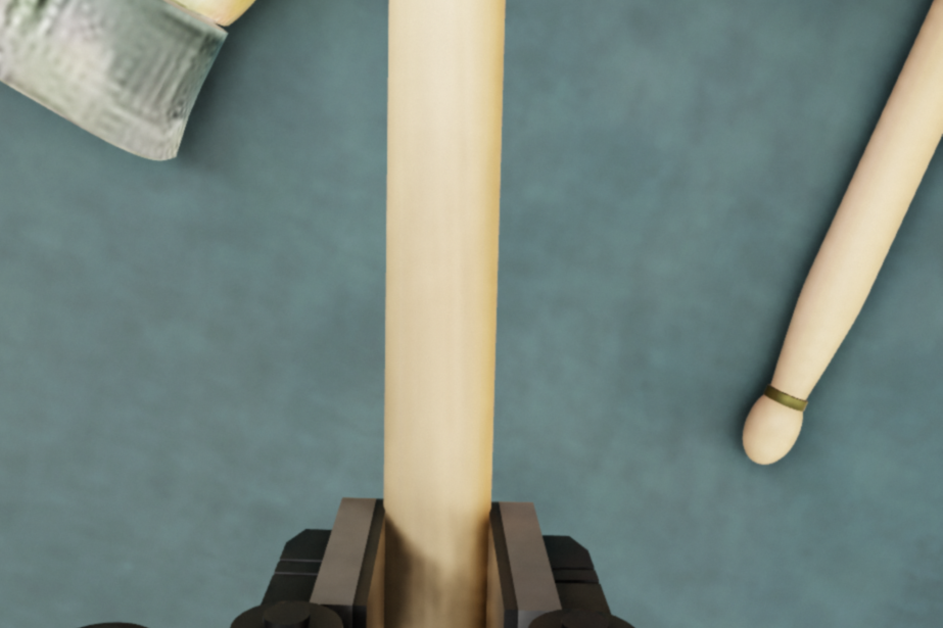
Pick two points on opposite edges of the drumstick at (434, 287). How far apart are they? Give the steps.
Physical span: about 1.5 cm
Edges: (386, 287), (497, 288)
Span in the image = sqrt((497 - 386)^2 + (288 - 287)^2) = 111 px
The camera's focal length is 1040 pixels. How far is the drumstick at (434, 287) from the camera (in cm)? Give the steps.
Depth = focal length * physical span / span in the image = 1040 * 1.5 / 111 = 14.1 cm
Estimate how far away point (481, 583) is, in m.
0.15
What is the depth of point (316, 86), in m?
0.27
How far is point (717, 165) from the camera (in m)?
0.28
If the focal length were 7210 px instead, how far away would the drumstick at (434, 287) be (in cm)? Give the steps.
Depth = focal length * physical span / span in the image = 7210 * 1.5 / 111 = 97.4 cm
